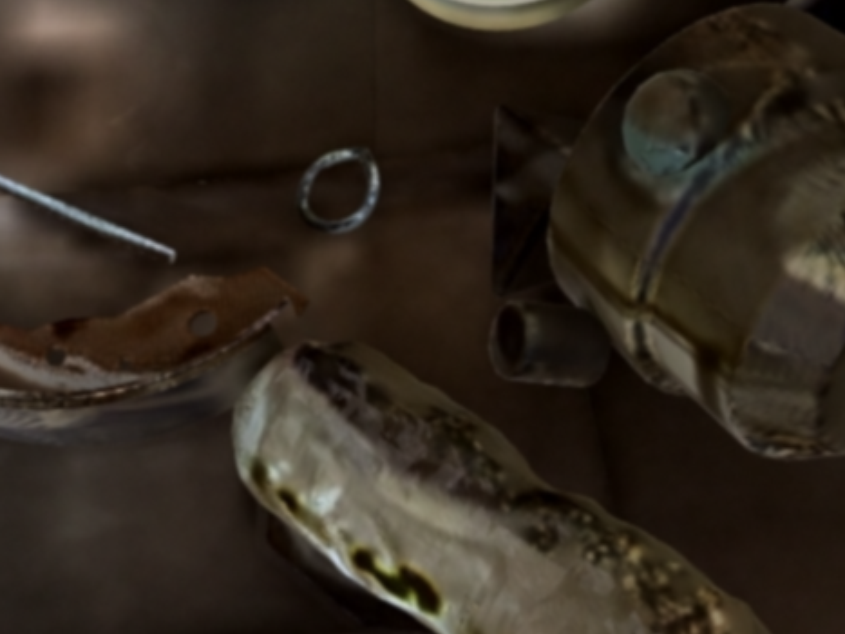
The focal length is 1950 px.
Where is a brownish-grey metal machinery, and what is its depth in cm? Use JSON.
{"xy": [739, 138], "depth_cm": 53.5}
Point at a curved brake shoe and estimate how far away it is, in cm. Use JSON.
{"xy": [75, 408], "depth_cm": 61.9}
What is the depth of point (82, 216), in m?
0.66
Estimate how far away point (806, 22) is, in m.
0.57
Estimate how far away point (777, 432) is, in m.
0.55
